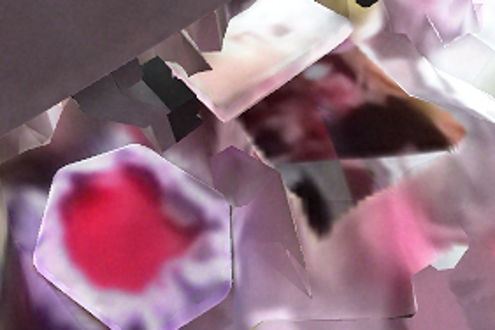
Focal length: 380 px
For the red-centred hexagon at 132,250, the width is 2.4 inches.
